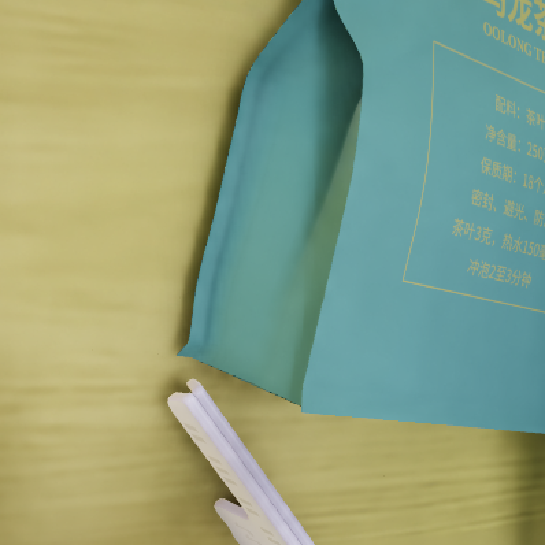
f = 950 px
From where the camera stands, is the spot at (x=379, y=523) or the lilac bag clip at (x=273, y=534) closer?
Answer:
The lilac bag clip at (x=273, y=534), it seems.
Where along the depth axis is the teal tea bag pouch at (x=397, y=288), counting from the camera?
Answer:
Depth: 28.0 cm.
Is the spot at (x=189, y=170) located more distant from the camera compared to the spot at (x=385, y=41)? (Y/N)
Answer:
Y
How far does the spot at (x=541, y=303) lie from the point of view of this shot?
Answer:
I'd say 32.0 cm.
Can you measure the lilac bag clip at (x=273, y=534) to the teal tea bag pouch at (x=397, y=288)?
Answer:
Just about 10.1 cm.
